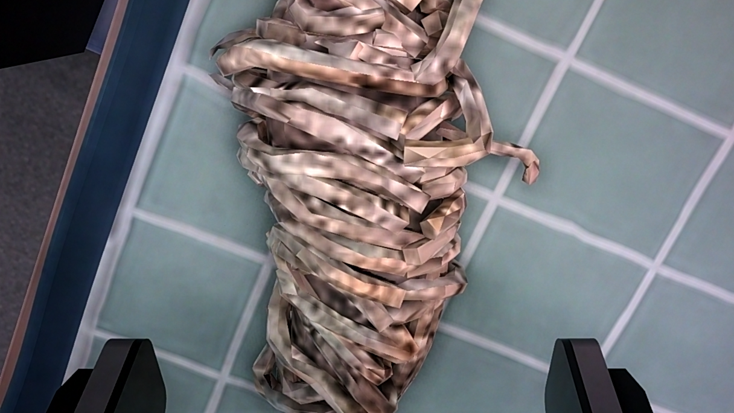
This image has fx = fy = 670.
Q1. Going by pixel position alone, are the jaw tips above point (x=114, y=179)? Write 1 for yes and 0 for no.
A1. 0.

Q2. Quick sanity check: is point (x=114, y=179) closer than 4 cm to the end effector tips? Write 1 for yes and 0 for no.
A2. 0

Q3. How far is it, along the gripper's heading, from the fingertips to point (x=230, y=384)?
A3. 3.2 cm.

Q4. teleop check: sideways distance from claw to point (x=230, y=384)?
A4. Left: 3.8 cm.

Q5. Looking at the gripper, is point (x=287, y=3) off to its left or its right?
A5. Left.

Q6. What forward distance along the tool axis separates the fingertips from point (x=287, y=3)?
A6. 3.8 cm.

